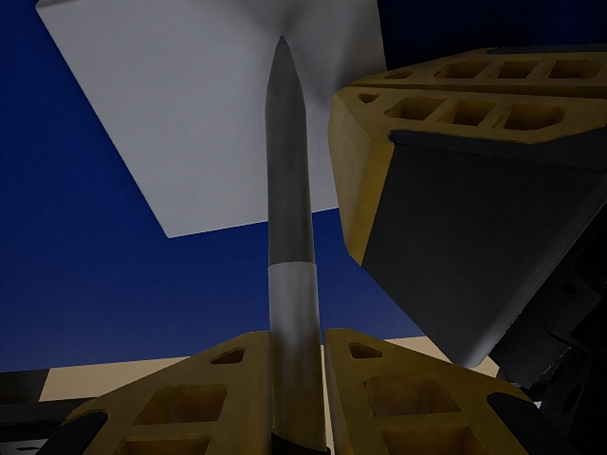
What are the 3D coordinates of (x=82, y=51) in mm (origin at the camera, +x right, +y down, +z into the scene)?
(-53, -42, 113)

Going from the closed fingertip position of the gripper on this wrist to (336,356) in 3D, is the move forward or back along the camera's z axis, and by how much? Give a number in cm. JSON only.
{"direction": "back", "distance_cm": 1.7}

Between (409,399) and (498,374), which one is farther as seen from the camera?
(498,374)

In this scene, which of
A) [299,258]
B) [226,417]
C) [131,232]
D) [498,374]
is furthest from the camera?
[498,374]

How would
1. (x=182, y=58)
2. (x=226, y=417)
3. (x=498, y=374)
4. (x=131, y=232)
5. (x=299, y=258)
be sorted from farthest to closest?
(x=498, y=374) → (x=131, y=232) → (x=182, y=58) → (x=299, y=258) → (x=226, y=417)

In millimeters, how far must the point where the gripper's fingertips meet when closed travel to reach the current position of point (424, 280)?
31

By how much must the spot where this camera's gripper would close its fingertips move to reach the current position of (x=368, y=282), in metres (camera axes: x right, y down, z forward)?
(0.029, -0.001, 0.101)

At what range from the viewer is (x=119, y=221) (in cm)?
16.3

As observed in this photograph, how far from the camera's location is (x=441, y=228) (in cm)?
8.9

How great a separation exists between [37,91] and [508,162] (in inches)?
4.65

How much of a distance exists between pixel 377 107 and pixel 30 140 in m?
0.102

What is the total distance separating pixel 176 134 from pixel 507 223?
0.299ft

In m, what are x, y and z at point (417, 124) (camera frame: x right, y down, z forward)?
(0.022, -0.020, 0.090)

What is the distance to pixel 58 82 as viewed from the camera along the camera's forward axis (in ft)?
0.404

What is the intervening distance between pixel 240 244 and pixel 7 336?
131mm

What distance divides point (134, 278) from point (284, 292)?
11.5cm

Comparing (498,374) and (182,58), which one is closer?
(182,58)

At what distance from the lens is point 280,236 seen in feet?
0.314

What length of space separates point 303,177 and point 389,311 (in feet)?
0.424

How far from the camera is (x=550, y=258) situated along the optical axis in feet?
0.258

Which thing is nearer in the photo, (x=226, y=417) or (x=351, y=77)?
(x=226, y=417)

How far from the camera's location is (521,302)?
0.290 ft

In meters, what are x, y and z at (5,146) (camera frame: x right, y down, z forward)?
(-0.088, -0.024, 0.138)

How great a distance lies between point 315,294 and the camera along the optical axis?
0.095 m

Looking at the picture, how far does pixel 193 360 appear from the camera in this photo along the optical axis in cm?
7.9

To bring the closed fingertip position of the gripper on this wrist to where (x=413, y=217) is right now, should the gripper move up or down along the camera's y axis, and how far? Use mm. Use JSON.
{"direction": "up", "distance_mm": 26}

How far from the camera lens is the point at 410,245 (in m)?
0.097
